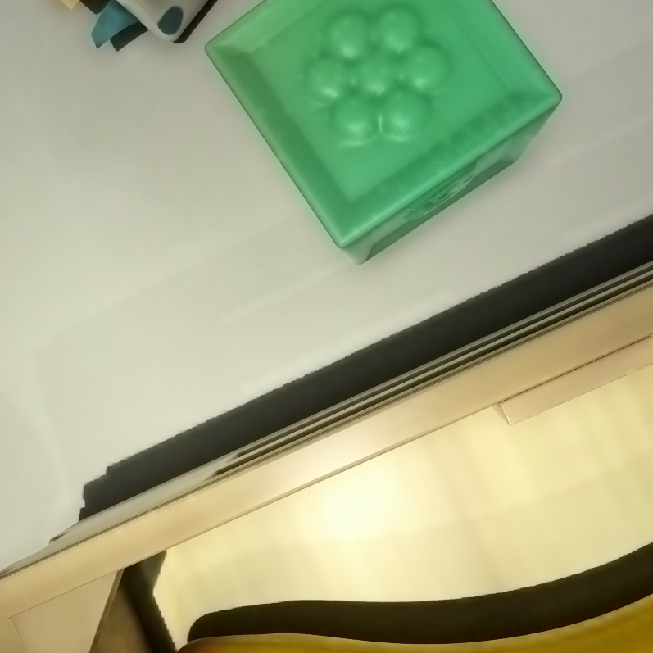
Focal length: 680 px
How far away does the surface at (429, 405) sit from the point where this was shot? 14.0 cm
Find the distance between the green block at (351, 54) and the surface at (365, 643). 14.2 cm
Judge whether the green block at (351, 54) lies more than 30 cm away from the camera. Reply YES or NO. NO
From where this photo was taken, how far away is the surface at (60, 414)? 20.6 cm
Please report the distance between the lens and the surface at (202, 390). 20.1 cm
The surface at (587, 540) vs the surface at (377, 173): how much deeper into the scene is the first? 4.3 cm
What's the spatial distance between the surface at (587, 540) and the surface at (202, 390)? 11.2 cm
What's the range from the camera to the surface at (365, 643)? 17.7 cm
